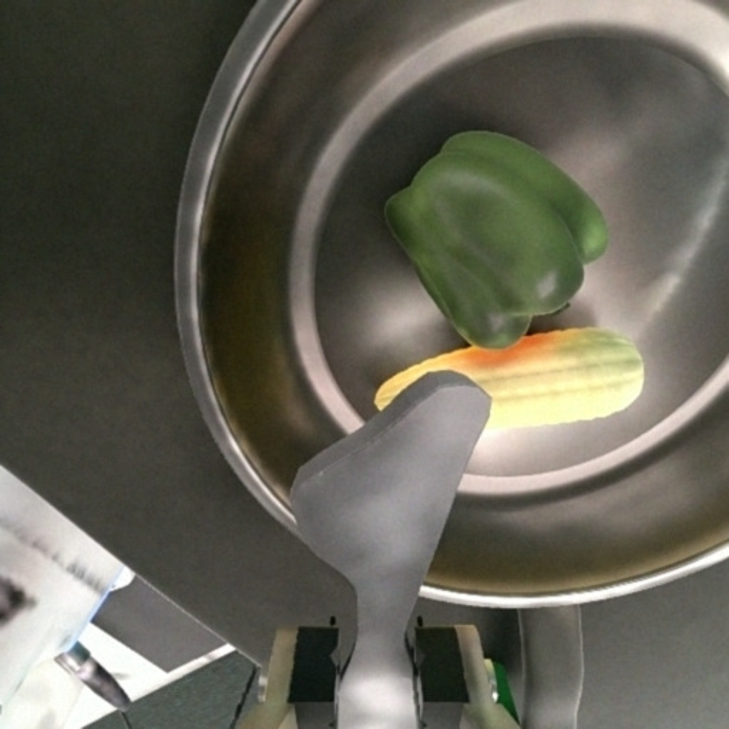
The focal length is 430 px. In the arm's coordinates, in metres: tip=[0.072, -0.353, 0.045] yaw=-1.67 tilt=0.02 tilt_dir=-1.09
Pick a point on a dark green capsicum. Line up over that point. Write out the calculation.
Dark green capsicum: at (490, 262)
Going straight down, the gripper lands at: (367, 433)
Gap right in the image: about 0.030 m
Gap up in the image: about 0.082 m
Image right, in the arm's axes = (cos(yaw), sin(yaw)) = (cos(-1.67), sin(-1.67)) = (-0.099, -0.995)
Image up, in the arm's axes = (-sin(yaw), cos(yaw)) = (0.995, -0.099)
Move = gap right * image right + gap up * image up = 0.030 * (-0.099, -0.995) + 0.082 * (0.995, -0.099) = (0.079, -0.038) m
Target = tip + move = (0.072, -0.353) + (0.079, -0.038) = (0.151, -0.391) m
Distance to move = sqrt(0.079^2 + (-0.038)^2) = 0.088 m
Lined up before moving (within 0.02 m)? 0.088 >= 0.02, so no
